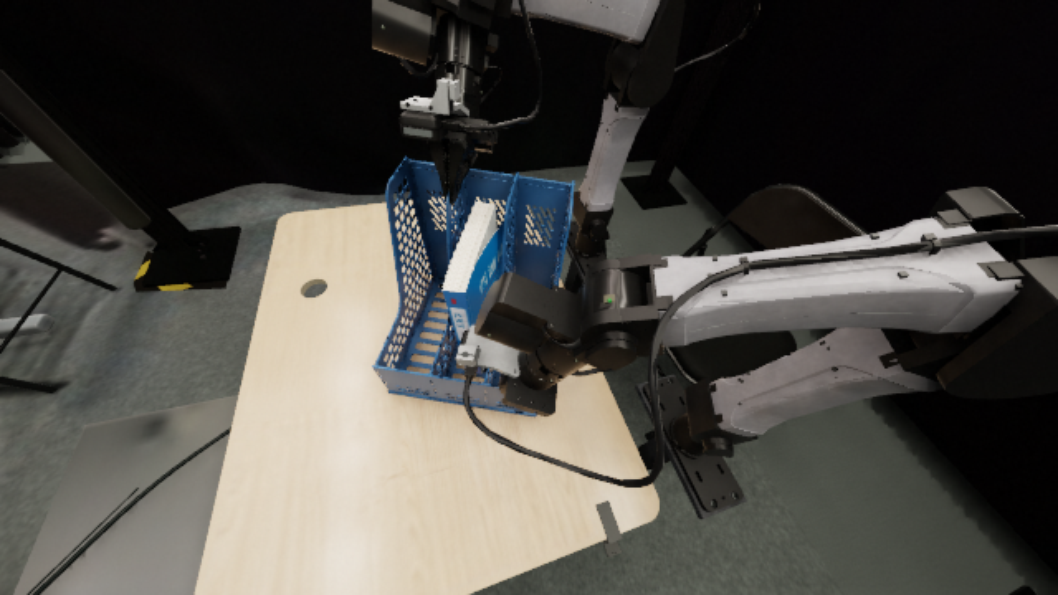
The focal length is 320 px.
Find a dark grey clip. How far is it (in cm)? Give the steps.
Location: (612, 524)
Opposite edges: (600, 502), (617, 553)
Size in the image = √((617 - 600)² + (553 - 502)²) = 54 px
Physical size ≈ 7.3 cm
Distance from the camera = focal length × physical size / size in the image = 320 × 7.3 / 54 = 43.3 cm
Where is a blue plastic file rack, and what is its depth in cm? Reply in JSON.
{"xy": [438, 257], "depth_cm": 63.6}
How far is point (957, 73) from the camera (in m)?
0.880
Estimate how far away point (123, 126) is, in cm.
114.6
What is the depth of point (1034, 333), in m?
0.172
